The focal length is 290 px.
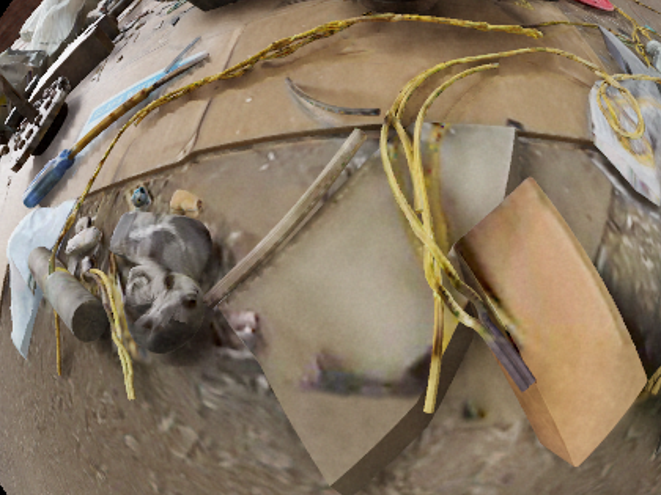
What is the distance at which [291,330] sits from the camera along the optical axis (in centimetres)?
10.9

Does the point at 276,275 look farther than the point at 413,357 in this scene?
Yes

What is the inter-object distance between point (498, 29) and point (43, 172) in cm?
39.7

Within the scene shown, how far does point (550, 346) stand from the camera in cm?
6.8

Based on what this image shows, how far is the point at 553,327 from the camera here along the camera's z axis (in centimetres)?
6.9

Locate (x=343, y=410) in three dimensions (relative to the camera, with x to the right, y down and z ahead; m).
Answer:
(0.004, 0.059, 0.094)

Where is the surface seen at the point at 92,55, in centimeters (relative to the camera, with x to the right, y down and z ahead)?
(-37.9, -29.6, 27.8)

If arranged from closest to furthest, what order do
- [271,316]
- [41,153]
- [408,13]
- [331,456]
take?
[331,456], [271,316], [408,13], [41,153]

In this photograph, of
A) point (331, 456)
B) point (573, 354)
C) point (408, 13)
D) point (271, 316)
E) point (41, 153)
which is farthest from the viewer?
point (41, 153)

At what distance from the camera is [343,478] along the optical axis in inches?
3.35

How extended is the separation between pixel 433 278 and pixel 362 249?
35 mm

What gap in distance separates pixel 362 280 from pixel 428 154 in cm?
6.3

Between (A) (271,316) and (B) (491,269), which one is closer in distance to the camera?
(B) (491,269)

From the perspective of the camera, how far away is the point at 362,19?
0.445ft

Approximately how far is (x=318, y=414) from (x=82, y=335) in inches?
5.80

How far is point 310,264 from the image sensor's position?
11.6cm

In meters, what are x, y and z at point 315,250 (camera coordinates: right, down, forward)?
(-0.006, 0.001, 0.117)

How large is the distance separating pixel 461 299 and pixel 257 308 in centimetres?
7.9

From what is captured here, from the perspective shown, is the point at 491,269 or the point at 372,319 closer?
the point at 491,269

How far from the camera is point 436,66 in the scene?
0.447 feet

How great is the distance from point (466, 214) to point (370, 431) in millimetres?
90

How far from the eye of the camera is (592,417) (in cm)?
5.6

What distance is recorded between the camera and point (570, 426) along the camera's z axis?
58 mm
